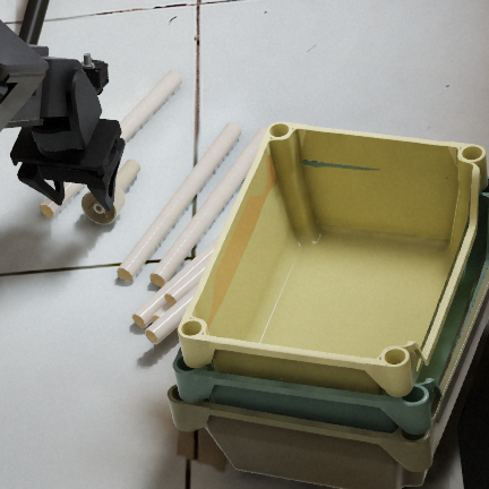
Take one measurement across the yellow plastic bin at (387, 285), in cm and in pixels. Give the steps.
Real size ≈ 23.3 cm
Edges: (217, 240), (461, 274)
Size in pixels = √((461 − 217)² + (274 − 240)²) = 246 px
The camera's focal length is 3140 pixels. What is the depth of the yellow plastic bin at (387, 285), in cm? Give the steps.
Distance from the camera = focal length × real size ÷ size in pixels = 3140 × 23.3 ÷ 246 = 297.4 cm
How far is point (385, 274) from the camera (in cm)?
307.5
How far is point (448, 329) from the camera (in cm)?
306.6
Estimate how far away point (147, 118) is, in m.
3.405
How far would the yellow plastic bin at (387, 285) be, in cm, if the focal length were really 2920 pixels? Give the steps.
Distance from the camera = focal length × real size ÷ size in pixels = 2920 × 23.3 ÷ 246 = 276.6 cm
